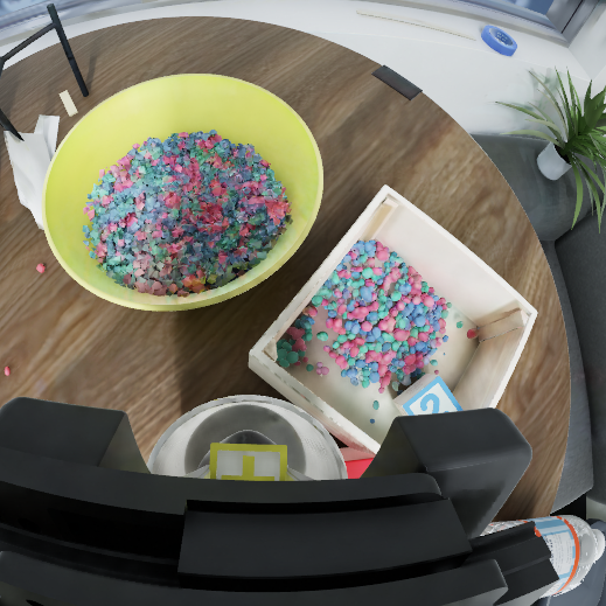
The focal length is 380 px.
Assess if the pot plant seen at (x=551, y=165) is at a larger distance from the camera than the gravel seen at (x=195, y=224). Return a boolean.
true
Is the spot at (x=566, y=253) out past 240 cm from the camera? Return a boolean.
false
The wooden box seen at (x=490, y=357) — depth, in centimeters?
Somewhere near 23.4 cm.
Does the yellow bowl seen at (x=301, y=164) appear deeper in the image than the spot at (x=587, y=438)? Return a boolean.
false
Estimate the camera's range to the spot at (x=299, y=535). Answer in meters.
Close to 0.033 m.
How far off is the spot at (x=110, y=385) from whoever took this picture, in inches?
Close to 8.9 in.
